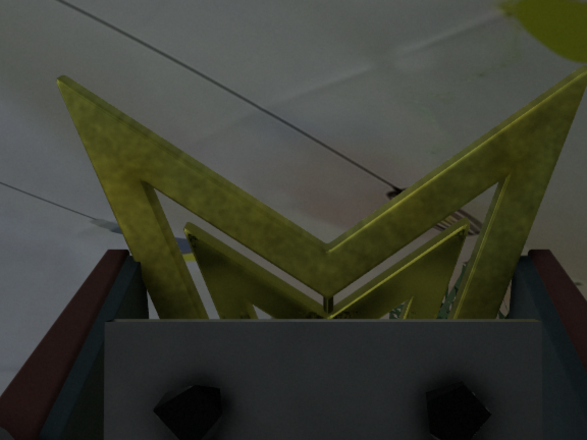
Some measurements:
[request] depth from camera for the point at (437, 358)
Round it. Answer in a sentence.
[reply] The depth is 6cm.
[request] depth from camera for the gold star tree topper at pixel (173, 289)
Round it. Answer in a sentence.
[reply] The depth is 18cm.
[request] depth from camera for the point at (216, 258)
Round it. Answer in a sentence.
[reply] The depth is 17cm.
[request] depth from camera for the point at (566, 378)
Round it. Answer in a sentence.
[reply] The depth is 14cm.
[request] depth from camera for the point at (478, 290)
Round it. Answer in a sentence.
[reply] The depth is 17cm.
[request] depth from camera for the point at (444, 206)
Round it. Answer in a sentence.
[reply] The depth is 17cm.
[request] What's farther from the viewpoint: the point at (584, 343) or the point at (140, 125)? Tell me briefly.
[reply] the point at (140, 125)
[request] How far apart, point to point, are the point at (140, 125) and the gold star tree topper at pixel (173, 289)? Round it. Tell me briefly.
[reply] Around 3cm, point to point.
